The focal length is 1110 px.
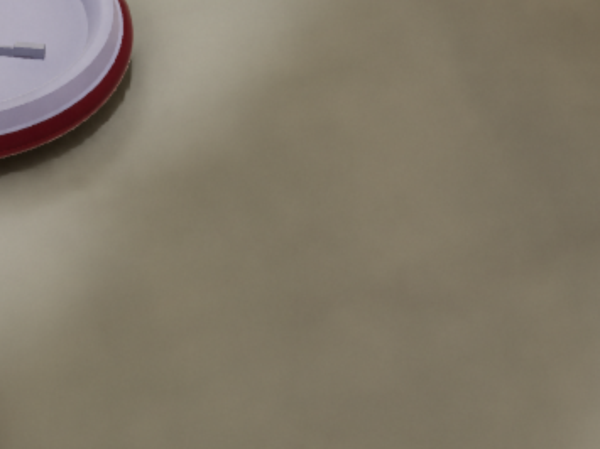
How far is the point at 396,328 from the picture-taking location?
0.129 m

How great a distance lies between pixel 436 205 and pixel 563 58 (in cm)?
4.0

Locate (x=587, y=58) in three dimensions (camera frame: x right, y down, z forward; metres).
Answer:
(0.042, -0.025, 0.169)

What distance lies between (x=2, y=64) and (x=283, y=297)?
4.8cm

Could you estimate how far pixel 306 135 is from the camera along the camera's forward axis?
148 millimetres

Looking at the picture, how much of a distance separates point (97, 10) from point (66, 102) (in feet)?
0.057

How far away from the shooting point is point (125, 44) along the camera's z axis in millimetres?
145

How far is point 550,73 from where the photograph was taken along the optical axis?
0.166 m

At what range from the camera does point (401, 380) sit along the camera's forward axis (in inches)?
4.88

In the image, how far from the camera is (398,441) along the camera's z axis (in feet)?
0.389

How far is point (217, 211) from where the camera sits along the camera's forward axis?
136mm

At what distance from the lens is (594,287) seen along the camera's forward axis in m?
0.138

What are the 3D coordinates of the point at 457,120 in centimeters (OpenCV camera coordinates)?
(2.1, -1.4, 15.5)

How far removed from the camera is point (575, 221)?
14.5 centimetres

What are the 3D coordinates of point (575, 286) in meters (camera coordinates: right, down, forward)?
(0.033, 0.007, 0.138)
